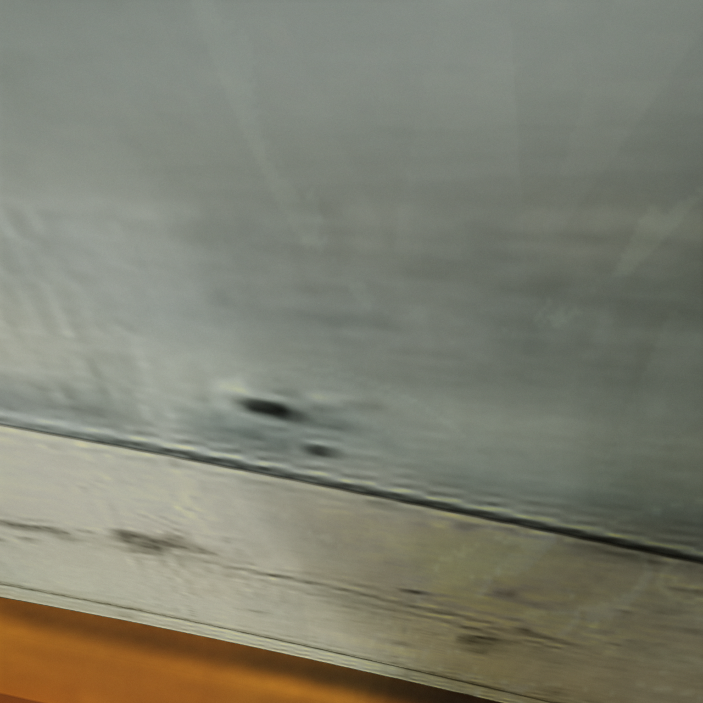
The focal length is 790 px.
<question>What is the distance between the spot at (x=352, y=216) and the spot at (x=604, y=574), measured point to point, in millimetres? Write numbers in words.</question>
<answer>Eighty-five millimetres</answer>
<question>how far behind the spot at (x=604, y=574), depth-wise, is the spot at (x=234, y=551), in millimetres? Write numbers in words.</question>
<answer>Twenty-nine millimetres</answer>
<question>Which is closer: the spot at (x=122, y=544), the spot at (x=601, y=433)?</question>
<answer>The spot at (x=601, y=433)</answer>
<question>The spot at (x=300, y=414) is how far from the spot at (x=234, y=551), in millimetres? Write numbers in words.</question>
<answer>Sixty-three millimetres</answer>
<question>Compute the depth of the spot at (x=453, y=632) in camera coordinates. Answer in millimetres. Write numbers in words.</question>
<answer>One hundred seventy-three millimetres</answer>
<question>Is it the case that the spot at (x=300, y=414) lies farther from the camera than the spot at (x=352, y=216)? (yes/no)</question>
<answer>Yes</answer>
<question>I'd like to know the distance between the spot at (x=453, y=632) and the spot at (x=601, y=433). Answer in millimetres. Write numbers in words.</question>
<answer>Ninety-four millimetres</answer>
